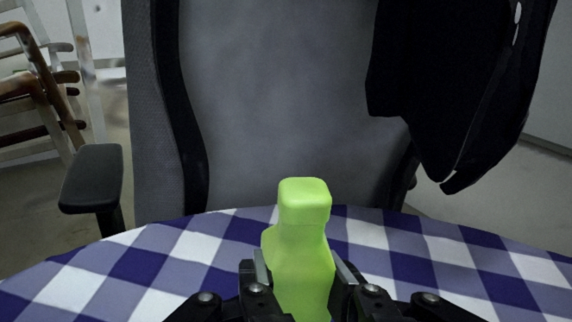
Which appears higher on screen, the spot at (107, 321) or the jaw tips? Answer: the jaw tips
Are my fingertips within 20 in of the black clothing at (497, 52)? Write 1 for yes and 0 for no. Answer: 1
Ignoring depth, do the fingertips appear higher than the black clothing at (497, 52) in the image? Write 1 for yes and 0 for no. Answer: 0
